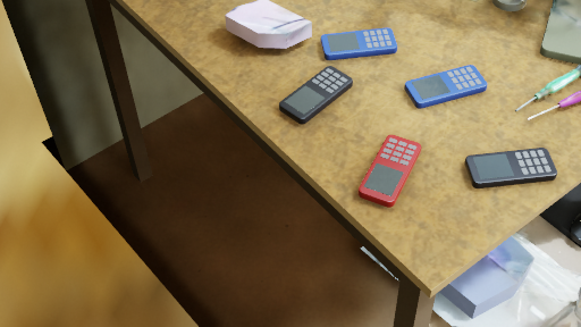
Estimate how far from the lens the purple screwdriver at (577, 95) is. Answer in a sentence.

The distance between the lens and the purple screwdriver at (577, 95) is 42.7 in.

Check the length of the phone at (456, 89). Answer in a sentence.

The overall length of the phone at (456, 89) works out to 4.4 in.

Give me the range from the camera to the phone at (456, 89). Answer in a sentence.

In this image, the depth of the phone at (456, 89) is roughly 43.5 in.

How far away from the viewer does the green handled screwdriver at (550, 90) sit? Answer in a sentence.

Looking through the camera, the green handled screwdriver at (550, 90) is about 43.3 in away.

